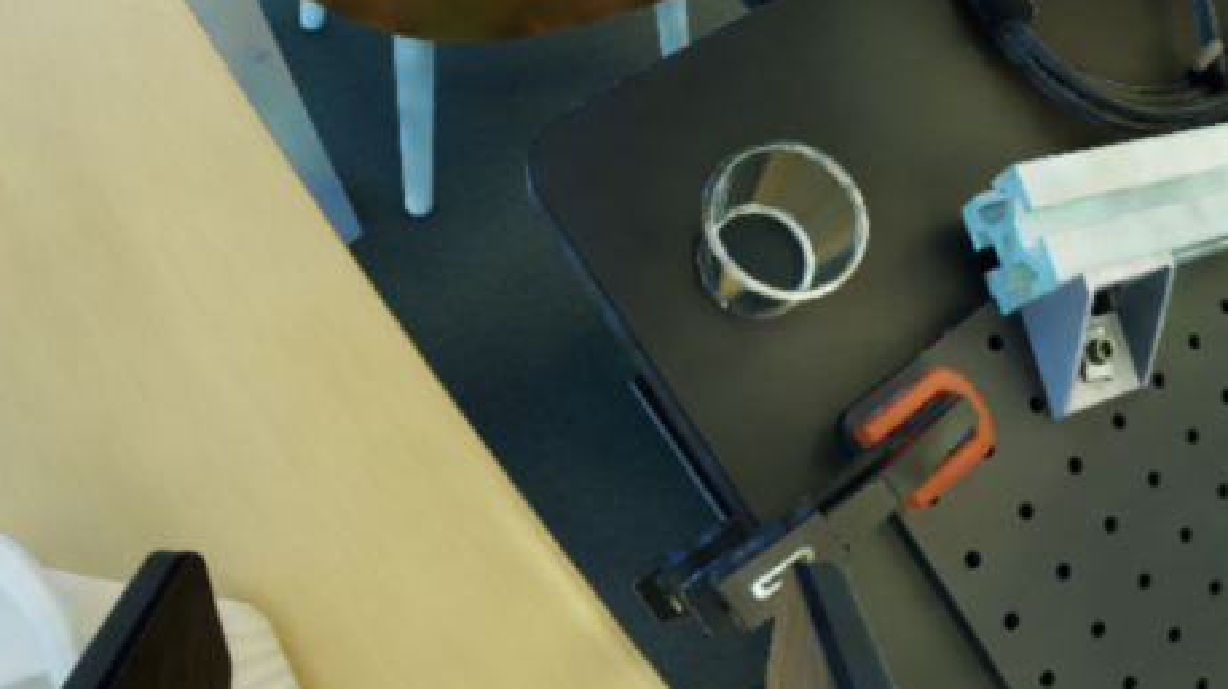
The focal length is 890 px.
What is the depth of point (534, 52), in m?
1.195
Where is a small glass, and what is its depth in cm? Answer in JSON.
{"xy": [794, 229], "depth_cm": 28.2}
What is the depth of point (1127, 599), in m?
0.249
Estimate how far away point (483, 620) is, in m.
0.273
